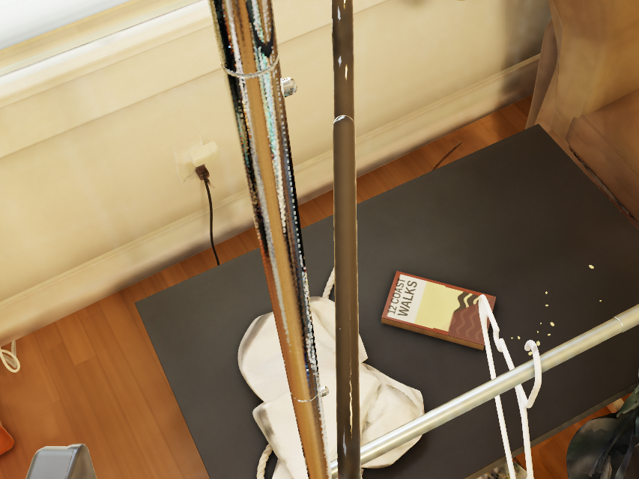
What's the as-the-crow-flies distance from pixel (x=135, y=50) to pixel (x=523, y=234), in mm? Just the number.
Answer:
785
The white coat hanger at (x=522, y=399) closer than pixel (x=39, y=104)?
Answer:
yes
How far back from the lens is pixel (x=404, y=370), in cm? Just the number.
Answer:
129.9
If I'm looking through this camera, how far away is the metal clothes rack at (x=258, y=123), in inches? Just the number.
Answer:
13.3
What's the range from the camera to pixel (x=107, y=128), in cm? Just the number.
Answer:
155.5
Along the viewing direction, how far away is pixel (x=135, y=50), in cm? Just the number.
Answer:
130.8
